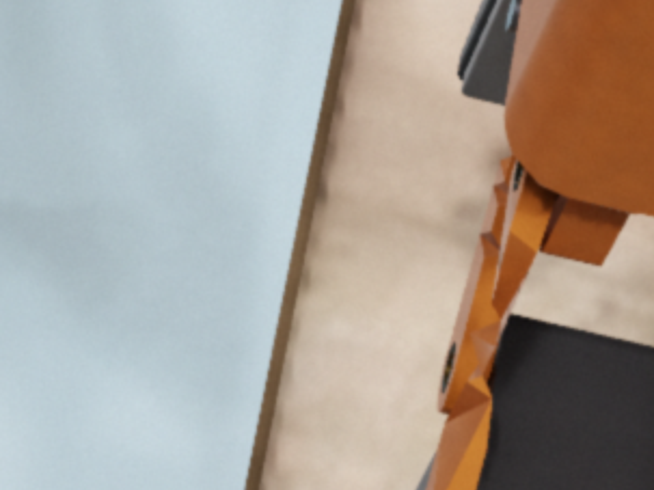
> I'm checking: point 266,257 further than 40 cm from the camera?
Yes
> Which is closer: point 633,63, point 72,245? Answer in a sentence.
Of point 633,63 and point 72,245, the lower depth value goes to point 633,63.
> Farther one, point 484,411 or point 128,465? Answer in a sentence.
From the camera's viewpoint, the farther of point 484,411 and point 128,465 is point 128,465.
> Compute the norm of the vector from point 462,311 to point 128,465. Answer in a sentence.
In the real scene, point 462,311 and point 128,465 are separated by 11.9 cm, point to point.
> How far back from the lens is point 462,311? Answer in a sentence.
The z-distance from the camera to point 462,311 is 46.6 cm.
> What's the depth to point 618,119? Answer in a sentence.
Point 618,119 has a depth from the camera of 41.8 cm.
